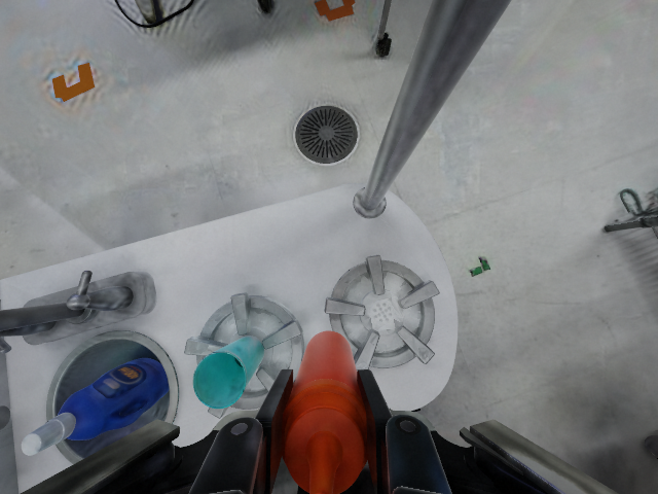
From where the camera is, is the surface at (353, 452) the more distant one compared to the faucet spout @ (27, 317)?
no
how far the red ketchup bottle @ (312, 435) from the blue bottle @ (109, 413)
No need to be exact. Tell me briefly.
Around 32 cm.
Which is nearer in depth, the red ketchup bottle @ (312, 435) or the blue bottle @ (109, 413)? Tell me briefly.
The red ketchup bottle.
